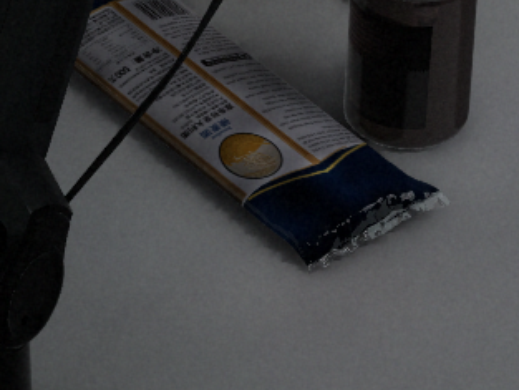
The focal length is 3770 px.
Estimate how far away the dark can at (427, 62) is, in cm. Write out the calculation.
Physical size ≈ 7.2 cm
Opposite edges: (346, 57), (472, 65)
Size in pixels = √((472 − 346)² + (65 − 57)²) = 126 px
Distance = focal length × physical size / size in pixels = 3770 × 7.2 / 126 = 215.4 cm
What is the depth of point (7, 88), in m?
1.816
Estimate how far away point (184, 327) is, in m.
2.045
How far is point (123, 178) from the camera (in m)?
2.145
